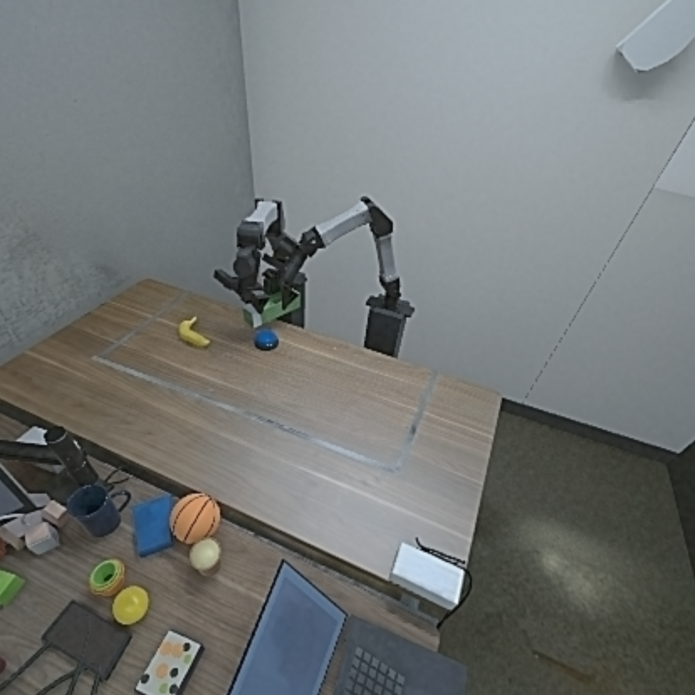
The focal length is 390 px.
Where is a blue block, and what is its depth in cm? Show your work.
Position in the image: (153, 534)
Endpoints: (151, 500), (159, 552)
Size in the image = √((159 - 151)² + (552 - 500)²) = 53 px
Actual size ≈ 12.7 cm
Depth = focal length · actual size / size in the image = 390 · 12.7 / 53 = 93.5 cm
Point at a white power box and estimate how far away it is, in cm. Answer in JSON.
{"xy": [433, 569], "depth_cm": 81.4}
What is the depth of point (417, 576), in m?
0.80
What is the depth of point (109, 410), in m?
1.12
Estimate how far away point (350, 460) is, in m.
1.05
